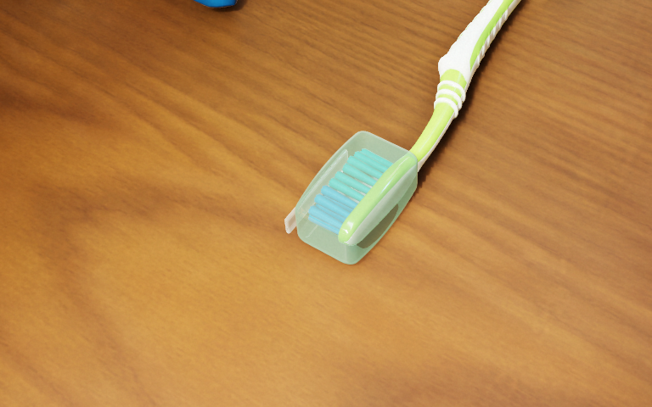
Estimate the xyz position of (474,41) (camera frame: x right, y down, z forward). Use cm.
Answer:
(4.6, -5.1, 32.3)

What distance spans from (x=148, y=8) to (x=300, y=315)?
0.138 metres

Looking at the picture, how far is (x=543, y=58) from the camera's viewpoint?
33.6cm

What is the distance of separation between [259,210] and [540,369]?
93 mm

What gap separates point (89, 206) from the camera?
0.309 metres

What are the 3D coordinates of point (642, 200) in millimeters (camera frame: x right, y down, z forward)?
(91, -1, 299)

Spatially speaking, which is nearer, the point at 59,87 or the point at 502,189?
the point at 502,189

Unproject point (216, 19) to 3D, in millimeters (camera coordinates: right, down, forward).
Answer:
(-38, -64, 356)

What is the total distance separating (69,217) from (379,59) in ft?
0.367

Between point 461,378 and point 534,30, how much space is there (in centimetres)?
13.3

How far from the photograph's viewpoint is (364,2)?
0.357 meters

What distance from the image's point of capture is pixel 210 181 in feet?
1.024

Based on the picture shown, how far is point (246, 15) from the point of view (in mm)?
356

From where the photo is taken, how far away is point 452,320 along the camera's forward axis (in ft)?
0.912

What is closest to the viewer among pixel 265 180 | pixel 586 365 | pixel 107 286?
pixel 586 365

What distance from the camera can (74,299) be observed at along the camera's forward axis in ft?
0.947

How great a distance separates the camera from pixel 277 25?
1.156ft

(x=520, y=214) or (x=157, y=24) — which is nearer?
(x=520, y=214)

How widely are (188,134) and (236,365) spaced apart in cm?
8.4

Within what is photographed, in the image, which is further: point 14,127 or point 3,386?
point 14,127

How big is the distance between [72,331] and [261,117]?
0.091 metres

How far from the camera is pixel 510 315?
27.8cm

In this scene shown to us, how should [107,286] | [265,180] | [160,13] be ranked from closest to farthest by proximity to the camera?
[107,286], [265,180], [160,13]
